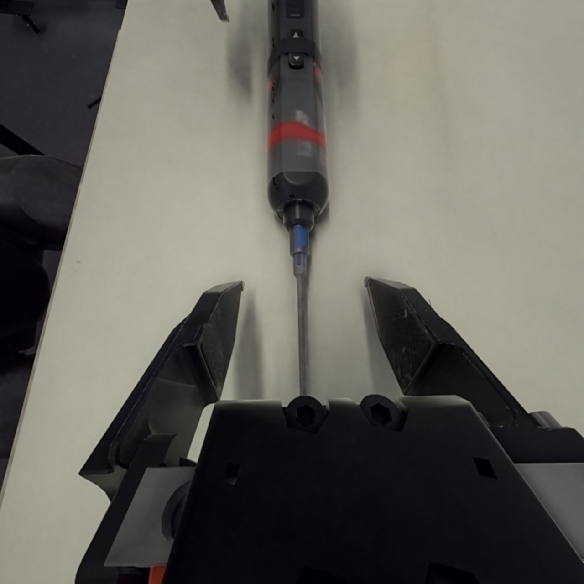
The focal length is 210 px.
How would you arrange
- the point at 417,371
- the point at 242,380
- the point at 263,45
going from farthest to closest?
the point at 263,45 → the point at 242,380 → the point at 417,371

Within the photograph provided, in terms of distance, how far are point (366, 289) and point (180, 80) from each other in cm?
19.1

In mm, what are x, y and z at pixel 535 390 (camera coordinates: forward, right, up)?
(118, 138, -56)

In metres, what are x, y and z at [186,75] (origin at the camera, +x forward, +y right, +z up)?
(0.146, -0.074, 0.152)

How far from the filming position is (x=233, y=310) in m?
0.091

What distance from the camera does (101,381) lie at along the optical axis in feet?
0.376

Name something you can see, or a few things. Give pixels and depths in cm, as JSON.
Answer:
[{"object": "electric screwdriver", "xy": [295, 91], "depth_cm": 10.8}]

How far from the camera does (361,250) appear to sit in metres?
0.129

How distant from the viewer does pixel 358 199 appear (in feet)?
0.440

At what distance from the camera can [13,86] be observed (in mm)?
1036

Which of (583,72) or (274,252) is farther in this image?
(583,72)

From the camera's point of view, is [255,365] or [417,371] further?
[255,365]

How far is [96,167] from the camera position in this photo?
0.440ft

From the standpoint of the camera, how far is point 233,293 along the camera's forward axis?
0.299 feet

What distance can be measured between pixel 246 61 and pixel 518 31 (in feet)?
0.677

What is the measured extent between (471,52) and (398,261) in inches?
6.82

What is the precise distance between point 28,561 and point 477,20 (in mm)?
435

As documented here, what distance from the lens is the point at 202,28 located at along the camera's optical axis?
0.153 metres
